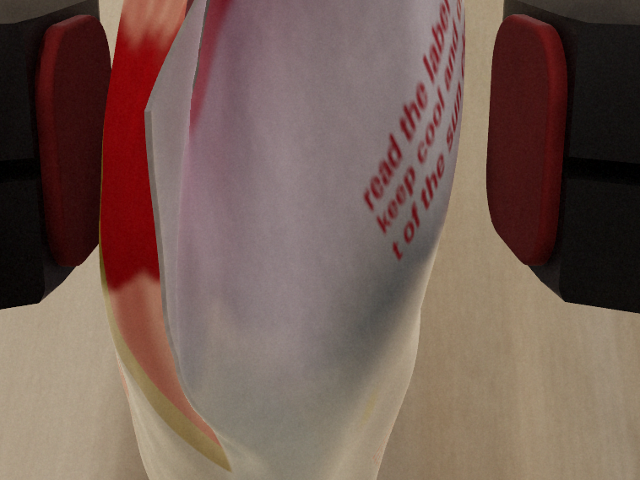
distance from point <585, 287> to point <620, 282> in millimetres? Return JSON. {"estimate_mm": 5}
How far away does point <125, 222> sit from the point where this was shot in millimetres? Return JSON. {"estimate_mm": 92}
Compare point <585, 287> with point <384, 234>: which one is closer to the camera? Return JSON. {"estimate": "point <384, 234>"}
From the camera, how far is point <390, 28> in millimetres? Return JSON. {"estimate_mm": 107}
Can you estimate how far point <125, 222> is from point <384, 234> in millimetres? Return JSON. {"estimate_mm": 28}
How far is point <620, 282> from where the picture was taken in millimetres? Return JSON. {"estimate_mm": 134}
